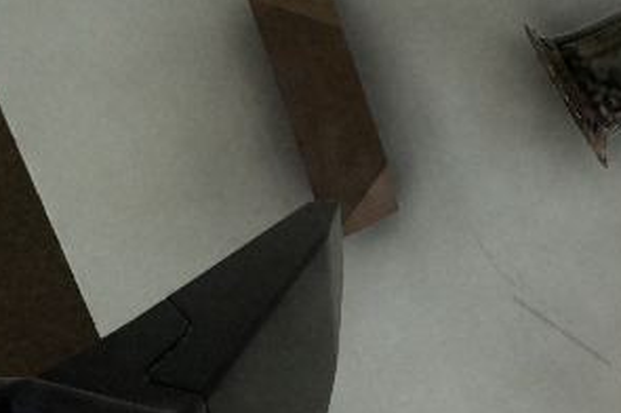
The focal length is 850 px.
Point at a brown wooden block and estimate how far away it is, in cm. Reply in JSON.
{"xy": [333, 106], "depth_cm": 20.8}
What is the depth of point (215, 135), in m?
0.228
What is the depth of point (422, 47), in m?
0.232
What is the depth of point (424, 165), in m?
0.232
